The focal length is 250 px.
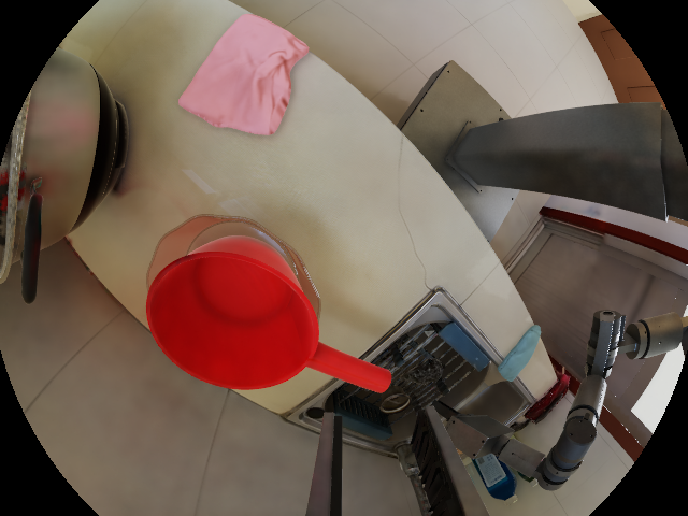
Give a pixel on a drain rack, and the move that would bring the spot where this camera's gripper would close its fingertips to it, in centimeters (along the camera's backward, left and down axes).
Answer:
(466,347), offset (-33.8, -22.6, 10.8)

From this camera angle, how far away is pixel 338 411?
0.45 m

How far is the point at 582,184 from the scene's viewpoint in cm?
30.0

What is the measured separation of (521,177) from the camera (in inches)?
18.69

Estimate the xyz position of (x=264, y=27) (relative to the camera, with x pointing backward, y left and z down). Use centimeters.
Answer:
(-20.5, 10.2, -29.8)

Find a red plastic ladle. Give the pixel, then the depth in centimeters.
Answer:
(192, 309), 27.0 centimeters

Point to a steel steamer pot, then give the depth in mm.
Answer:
[81,184], 153 mm

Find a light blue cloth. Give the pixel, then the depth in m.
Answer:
(519, 360), 0.436 m

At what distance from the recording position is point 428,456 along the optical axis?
0.06 m

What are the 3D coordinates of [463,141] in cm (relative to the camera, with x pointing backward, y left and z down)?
(-66.3, -38.6, -37.5)

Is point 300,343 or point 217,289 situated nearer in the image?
point 300,343

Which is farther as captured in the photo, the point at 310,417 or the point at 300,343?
the point at 310,417

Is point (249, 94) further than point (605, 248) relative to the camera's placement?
No

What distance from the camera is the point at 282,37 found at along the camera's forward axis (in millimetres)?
213

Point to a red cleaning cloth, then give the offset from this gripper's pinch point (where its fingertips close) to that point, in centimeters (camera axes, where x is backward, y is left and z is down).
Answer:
[559,390], offset (-47.3, -77.5, 41.8)

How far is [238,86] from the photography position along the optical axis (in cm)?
22.8

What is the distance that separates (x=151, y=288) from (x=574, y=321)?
4.691 feet

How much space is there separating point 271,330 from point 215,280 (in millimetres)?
101

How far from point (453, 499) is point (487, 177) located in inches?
30.50

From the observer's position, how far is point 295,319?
29.2 cm

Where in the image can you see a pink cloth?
[234,82]

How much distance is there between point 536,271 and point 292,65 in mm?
1543

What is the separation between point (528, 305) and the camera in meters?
1.06
